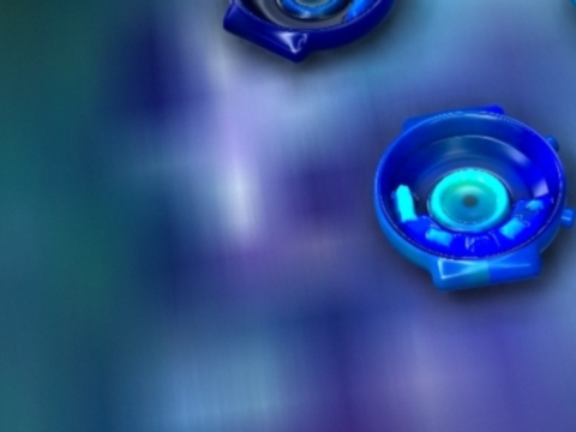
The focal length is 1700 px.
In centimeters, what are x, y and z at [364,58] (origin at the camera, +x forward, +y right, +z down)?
(43.5, 2.0, -4.0)

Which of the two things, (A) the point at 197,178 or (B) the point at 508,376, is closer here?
(B) the point at 508,376

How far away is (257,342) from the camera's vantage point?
1.272 feet

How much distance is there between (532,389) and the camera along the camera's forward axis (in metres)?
0.374

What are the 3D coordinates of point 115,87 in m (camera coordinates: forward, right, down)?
(0.437, -0.044, -0.033)

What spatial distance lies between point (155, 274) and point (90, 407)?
0.038 meters

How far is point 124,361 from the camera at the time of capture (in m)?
0.388

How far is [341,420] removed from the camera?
14.71 inches

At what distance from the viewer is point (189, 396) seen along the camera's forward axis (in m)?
0.381

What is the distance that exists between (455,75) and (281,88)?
44 millimetres

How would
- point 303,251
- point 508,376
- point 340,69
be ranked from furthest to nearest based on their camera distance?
point 340,69 → point 303,251 → point 508,376

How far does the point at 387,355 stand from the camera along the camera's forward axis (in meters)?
0.382

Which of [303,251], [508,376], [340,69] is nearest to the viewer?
[508,376]

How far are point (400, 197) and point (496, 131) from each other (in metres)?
0.030

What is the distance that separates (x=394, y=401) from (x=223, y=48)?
0.114 meters

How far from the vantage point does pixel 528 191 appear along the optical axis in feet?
1.319

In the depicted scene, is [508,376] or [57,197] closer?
[508,376]

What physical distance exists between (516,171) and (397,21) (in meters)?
0.059

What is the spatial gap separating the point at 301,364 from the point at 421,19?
4.21 inches

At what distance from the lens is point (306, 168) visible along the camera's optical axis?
416mm

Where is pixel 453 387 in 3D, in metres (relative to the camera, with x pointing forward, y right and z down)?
(0.376, 0.037, 0.038)

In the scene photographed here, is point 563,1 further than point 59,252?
Yes

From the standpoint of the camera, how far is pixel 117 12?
0.452 m
